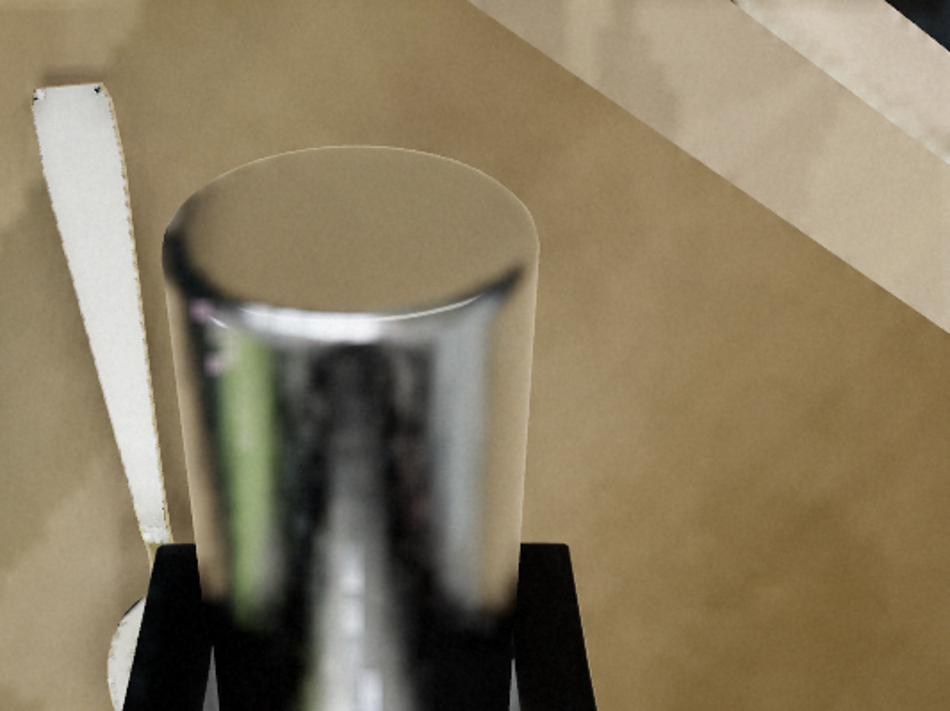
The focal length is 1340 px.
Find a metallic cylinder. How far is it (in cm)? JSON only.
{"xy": [387, 524], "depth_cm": 10.6}
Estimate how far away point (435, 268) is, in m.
0.101
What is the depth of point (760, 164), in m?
0.116
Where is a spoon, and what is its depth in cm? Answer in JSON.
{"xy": [111, 271], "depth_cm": 23.0}
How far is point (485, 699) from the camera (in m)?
0.126
